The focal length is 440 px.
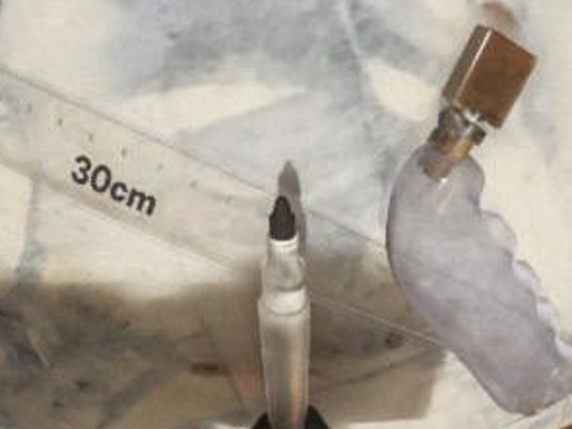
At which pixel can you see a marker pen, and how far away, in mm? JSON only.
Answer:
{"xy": [284, 379], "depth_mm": 105}

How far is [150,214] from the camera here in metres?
0.117

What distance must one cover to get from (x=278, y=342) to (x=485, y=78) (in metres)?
0.077

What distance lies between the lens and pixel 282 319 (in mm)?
93

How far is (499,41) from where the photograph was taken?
0.278 ft

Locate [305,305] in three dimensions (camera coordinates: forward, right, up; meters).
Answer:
(0.095, 0.004, -0.020)

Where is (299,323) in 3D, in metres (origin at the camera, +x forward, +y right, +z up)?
(0.095, 0.003, -0.024)

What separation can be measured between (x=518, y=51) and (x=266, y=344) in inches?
3.56

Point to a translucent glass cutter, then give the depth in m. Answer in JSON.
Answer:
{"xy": [470, 305], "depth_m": 0.113}

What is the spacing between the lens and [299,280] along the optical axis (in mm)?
90

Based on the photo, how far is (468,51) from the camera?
91 mm

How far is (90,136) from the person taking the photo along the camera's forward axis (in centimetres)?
10.4

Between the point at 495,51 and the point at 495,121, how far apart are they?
0.017 metres

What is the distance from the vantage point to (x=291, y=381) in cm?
10.5

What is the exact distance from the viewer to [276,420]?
0.386 ft
